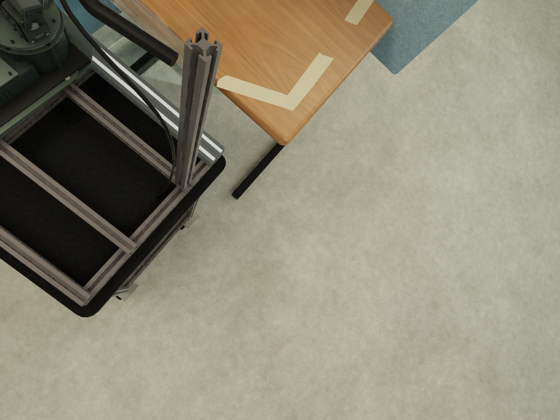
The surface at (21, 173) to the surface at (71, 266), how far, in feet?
about 0.6 ft

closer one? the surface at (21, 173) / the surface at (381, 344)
the surface at (21, 173)

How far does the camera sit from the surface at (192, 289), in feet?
about 4.0 ft

